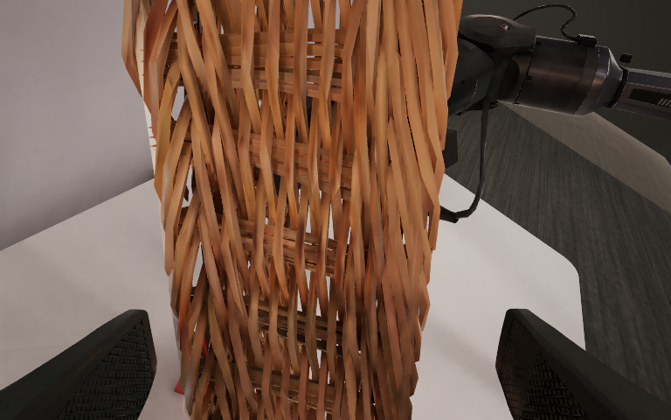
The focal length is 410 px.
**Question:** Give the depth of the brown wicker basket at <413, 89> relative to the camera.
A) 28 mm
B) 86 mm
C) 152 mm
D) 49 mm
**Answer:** B

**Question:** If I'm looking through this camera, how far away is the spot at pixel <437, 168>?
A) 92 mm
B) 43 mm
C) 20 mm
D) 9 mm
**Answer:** A

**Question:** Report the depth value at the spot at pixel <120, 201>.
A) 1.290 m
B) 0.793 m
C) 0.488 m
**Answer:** C

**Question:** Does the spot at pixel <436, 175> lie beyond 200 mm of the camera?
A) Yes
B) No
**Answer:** B

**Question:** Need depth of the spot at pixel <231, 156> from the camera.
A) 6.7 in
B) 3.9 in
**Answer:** B

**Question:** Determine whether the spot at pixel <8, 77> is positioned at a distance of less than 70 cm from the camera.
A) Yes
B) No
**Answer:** A

